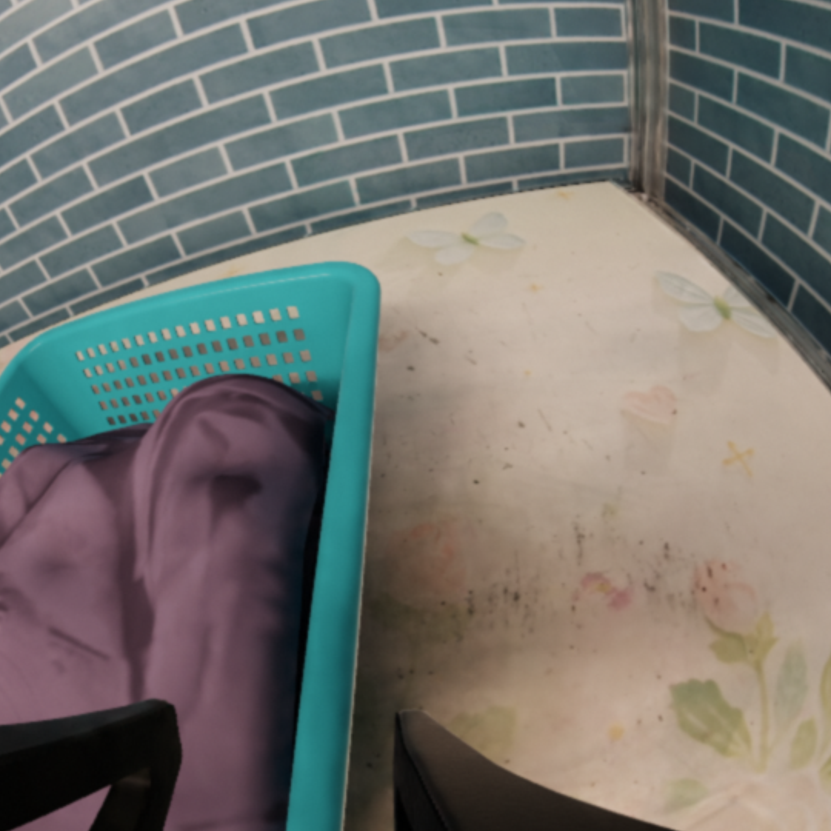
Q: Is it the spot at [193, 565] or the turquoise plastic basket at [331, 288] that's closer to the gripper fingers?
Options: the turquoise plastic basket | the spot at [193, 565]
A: the spot at [193, 565]
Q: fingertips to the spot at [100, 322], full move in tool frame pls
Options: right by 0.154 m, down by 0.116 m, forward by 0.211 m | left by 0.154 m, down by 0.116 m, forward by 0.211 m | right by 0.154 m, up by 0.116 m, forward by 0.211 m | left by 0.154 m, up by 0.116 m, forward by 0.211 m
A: left by 0.154 m, up by 0.116 m, forward by 0.211 m
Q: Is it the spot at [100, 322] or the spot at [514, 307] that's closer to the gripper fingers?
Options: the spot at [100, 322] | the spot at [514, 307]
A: the spot at [100, 322]
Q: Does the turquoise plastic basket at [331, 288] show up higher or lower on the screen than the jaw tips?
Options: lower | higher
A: higher
